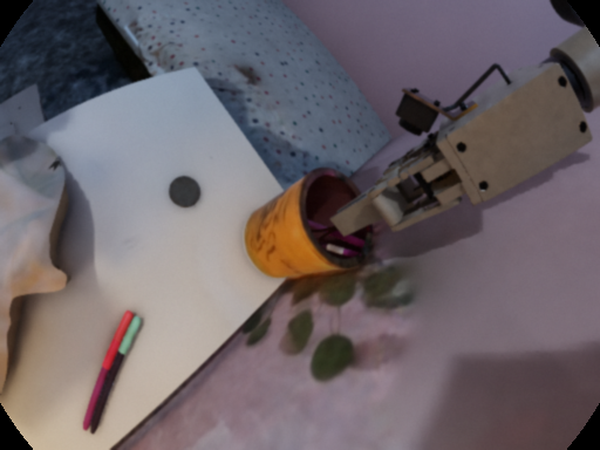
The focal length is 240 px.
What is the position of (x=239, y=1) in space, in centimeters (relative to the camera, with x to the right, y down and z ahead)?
(-31.6, -117.0, 84.4)

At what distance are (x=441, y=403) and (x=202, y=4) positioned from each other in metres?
1.339

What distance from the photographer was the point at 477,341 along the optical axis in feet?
0.283

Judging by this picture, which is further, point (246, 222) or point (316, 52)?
point (316, 52)

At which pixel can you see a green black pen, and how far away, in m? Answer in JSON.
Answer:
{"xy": [135, 321], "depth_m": 0.195}

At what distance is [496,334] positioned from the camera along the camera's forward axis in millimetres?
81

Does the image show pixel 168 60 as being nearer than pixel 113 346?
No

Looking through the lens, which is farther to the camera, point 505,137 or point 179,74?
point 179,74

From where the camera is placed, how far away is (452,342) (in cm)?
9.7

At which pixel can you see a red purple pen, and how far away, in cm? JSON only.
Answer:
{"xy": [113, 346], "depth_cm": 17.1}

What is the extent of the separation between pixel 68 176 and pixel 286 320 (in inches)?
12.04

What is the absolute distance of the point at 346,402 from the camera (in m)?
0.106

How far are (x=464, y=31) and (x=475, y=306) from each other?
1386 millimetres

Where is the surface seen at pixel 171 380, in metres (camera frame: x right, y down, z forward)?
(-0.145, 0.175, 0.205)

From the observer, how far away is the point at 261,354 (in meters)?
0.204

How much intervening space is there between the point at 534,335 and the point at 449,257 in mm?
97

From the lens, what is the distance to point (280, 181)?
71.5cm

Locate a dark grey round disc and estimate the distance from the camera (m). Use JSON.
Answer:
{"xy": [183, 185], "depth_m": 0.273}

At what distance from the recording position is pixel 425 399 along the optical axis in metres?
0.080

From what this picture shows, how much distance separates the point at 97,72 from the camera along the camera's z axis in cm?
77.5
